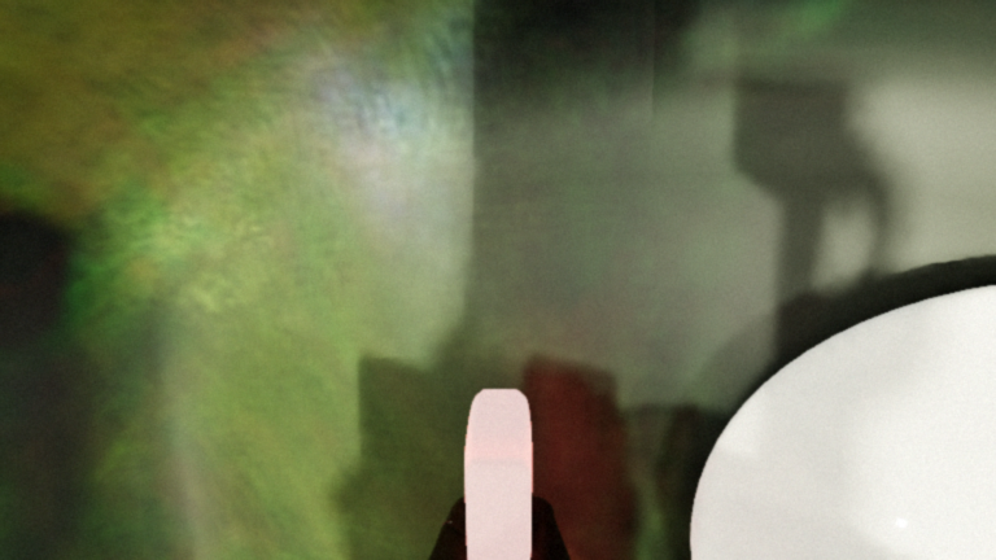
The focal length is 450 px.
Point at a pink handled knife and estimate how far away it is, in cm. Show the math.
Position in the image: (498, 449)
Edges: (464, 474), (531, 474)
Apparent span = 531 - 464 = 67 px
Physical span ≈ 1.0 cm
Depth = focal length * physical span / apparent span = 450 * 1.0 / 67 = 6.7 cm
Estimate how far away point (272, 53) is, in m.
0.085
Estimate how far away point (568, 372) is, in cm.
9.7
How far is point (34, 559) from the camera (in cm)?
12.3
